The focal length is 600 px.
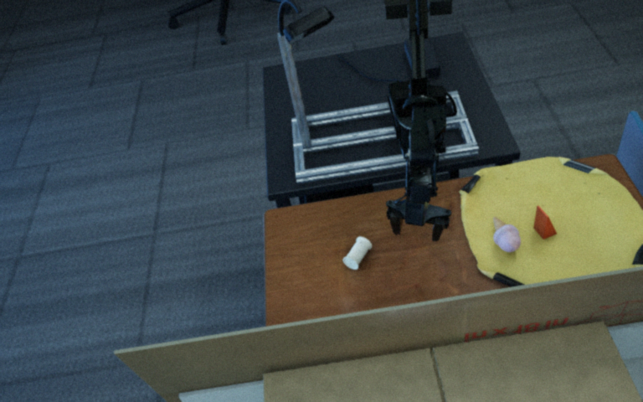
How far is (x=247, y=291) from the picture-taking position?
1894 mm

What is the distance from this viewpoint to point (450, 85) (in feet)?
4.637

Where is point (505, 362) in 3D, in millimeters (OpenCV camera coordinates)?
(258, 226, 845)

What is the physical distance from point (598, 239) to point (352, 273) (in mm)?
407

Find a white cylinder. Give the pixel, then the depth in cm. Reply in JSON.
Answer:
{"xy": [352, 258], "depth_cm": 100.3}

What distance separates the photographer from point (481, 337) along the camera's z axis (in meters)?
0.878

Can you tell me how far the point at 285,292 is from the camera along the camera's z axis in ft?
3.318

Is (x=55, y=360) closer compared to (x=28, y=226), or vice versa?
(x=55, y=360)

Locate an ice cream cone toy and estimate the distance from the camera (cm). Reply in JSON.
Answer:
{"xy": [506, 234], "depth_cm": 97.3}

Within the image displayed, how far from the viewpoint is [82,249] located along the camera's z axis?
2.125 metres

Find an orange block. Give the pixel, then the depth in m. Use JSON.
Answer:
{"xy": [544, 228], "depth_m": 0.984}

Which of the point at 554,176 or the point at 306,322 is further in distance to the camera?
the point at 554,176

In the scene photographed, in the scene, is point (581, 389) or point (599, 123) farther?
point (599, 123)

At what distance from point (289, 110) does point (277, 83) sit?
0.120m

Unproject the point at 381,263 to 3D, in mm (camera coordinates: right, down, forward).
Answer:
(102, 106, 1023)

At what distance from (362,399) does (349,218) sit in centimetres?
36.2

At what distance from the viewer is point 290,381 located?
87.3 centimetres

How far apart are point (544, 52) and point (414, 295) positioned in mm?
1889

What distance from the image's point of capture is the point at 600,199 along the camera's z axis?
1.044m

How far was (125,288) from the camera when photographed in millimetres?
1977
